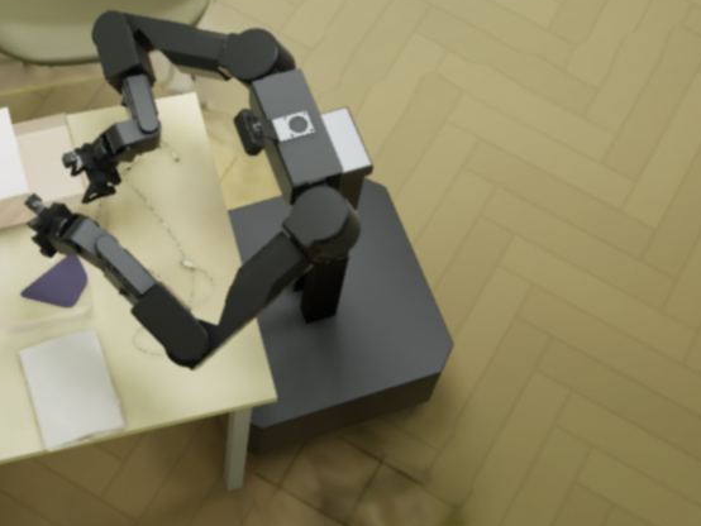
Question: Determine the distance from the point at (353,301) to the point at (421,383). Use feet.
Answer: ~0.9 feet

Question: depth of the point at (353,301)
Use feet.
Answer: ~12.9 feet

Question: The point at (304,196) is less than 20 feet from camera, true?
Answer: yes

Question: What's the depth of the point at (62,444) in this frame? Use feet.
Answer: ~10.4 feet

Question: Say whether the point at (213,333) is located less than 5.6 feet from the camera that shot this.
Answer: no

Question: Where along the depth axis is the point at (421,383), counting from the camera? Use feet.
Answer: ~12.8 feet

